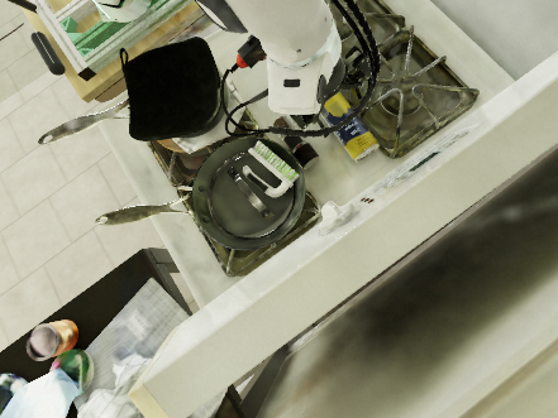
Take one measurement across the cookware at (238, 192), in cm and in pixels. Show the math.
Actual size ≈ 16.6 cm
Endpoints: (212, 175), (283, 223)
Size in pixels = sqrt((283 - 212)^2 + (223 - 175)^2) = 86 px
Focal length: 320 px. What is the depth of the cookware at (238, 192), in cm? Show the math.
Depth = focal length * actual size / size in pixels = 320 * 16.6 / 86 = 61.8 cm
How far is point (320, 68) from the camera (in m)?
0.372
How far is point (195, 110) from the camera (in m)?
0.565
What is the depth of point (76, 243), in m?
1.651
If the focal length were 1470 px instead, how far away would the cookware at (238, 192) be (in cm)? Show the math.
Depth = focal length * actual size / size in pixels = 1470 * 16.6 / 86 = 283.7 cm
